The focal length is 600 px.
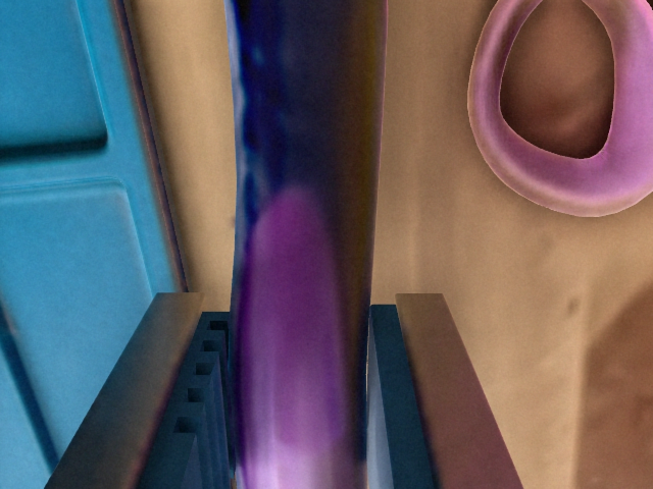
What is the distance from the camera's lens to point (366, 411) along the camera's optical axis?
0.076m

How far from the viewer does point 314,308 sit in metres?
0.062

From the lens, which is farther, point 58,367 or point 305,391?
point 58,367

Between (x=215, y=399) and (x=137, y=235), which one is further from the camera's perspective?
(x=137, y=235)

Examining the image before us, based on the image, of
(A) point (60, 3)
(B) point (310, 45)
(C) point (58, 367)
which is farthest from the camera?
(C) point (58, 367)

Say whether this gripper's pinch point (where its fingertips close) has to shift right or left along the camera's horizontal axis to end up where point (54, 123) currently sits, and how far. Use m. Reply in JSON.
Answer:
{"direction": "left", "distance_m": 0.036}

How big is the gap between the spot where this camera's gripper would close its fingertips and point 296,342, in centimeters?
1.3

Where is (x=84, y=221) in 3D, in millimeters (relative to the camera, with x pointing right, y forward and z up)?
(-37, 92, 4)

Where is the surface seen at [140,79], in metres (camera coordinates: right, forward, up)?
(-0.025, 0.082, 0.023)

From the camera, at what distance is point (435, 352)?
0.060 metres

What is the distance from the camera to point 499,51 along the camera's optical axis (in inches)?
2.94

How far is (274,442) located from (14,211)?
0.055 meters

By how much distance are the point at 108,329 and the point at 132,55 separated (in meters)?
0.046

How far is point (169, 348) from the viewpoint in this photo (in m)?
0.060

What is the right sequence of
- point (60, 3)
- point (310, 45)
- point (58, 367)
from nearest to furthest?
point (310, 45), point (60, 3), point (58, 367)

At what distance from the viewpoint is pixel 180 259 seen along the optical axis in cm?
9.3

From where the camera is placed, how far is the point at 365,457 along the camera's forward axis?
0.249 feet

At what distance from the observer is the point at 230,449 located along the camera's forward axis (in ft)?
0.232

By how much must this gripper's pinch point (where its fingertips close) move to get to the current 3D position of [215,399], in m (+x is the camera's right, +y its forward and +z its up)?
(-0.008, -0.013, 0.000)

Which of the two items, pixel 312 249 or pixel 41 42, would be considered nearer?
pixel 312 249

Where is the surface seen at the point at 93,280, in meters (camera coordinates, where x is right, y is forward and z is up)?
(-0.038, 0.096, -0.006)

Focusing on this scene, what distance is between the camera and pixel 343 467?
7.2 centimetres

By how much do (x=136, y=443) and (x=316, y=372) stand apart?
2.2cm

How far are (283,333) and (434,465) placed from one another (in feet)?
0.074

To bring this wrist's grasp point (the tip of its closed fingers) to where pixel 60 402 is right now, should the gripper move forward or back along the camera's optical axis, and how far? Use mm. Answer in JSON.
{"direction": "forward", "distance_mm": 32}

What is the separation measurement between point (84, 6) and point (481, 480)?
0.072 metres

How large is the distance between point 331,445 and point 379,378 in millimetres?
17
